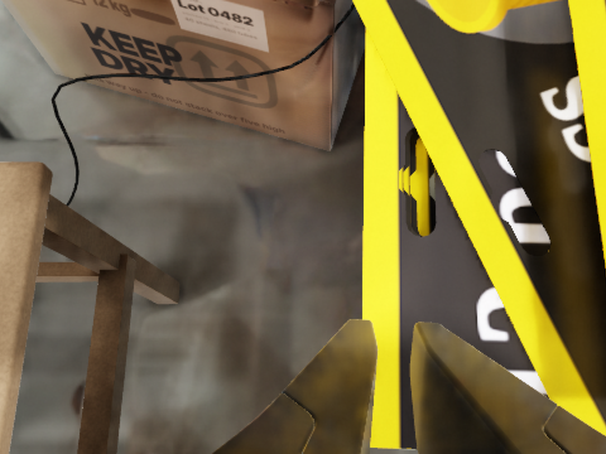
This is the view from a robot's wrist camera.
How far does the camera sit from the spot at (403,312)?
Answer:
12.8 centimetres
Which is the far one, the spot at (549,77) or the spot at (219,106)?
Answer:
the spot at (219,106)
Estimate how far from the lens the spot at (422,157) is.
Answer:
14.4 centimetres
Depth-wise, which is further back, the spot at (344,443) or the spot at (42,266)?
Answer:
the spot at (42,266)
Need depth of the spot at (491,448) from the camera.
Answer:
6.7 centimetres
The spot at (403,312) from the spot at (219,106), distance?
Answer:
92.4 centimetres
